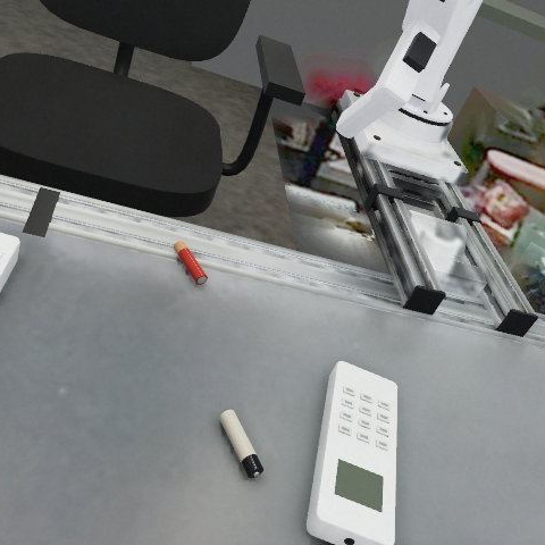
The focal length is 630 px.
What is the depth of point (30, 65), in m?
1.31
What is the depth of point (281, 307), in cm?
50.6
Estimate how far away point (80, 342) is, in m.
0.40
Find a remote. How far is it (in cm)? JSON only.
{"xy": [358, 517], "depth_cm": 35.2}
